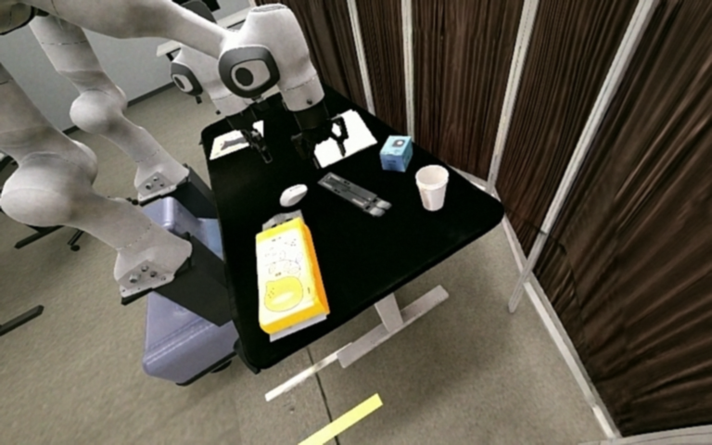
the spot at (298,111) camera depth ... 0.589 meters
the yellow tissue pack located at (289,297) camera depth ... 0.554 meters
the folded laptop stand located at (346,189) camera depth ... 0.829 meters
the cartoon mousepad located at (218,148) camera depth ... 1.260 meters
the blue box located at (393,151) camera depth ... 0.799 meters
